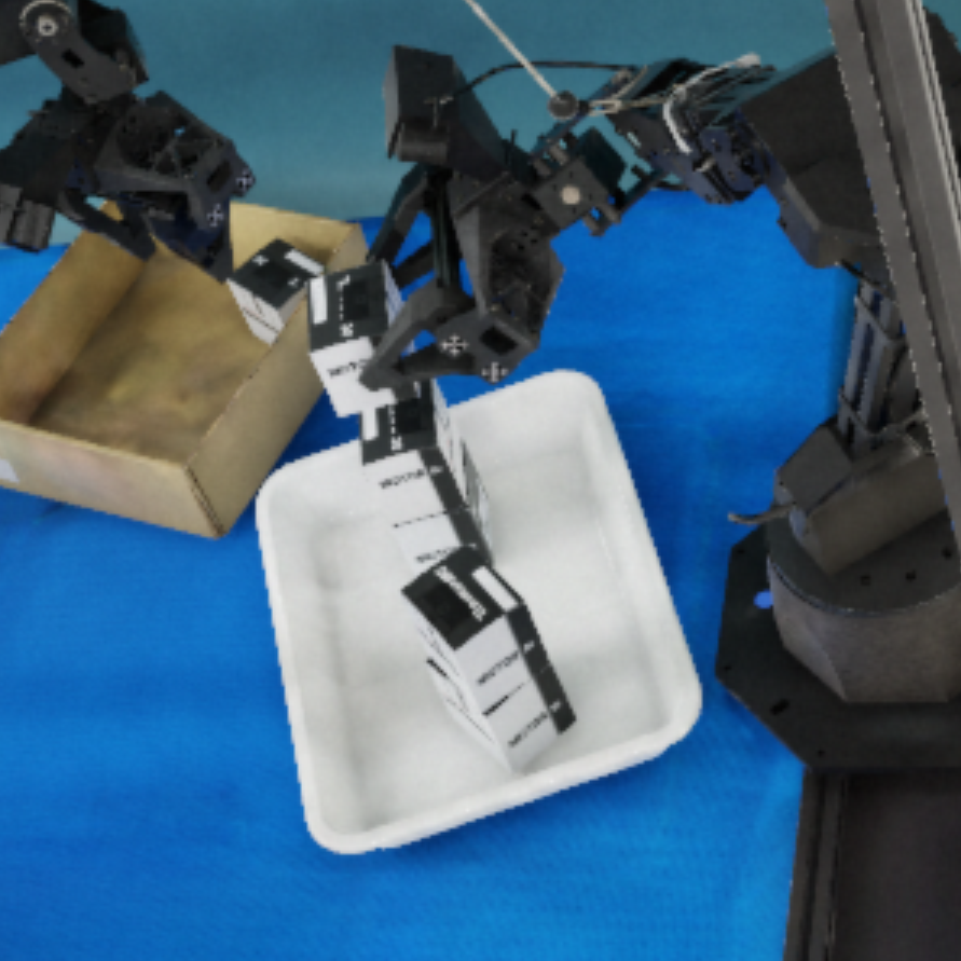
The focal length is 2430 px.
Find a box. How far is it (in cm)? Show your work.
Position in the image: (464, 645)
Edge pixels: (432, 566), (518, 685)
Apparent size = sqrt((518 - 432)^2 + (685 - 566)^2) = 147 px
Actual size: about 7.9 cm
Depth = focal length * actual size / apparent size = 2430 * 7.9 / 147 = 130.6 cm
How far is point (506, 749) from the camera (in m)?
1.323
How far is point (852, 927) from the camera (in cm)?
121.7
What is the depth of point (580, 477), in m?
1.484
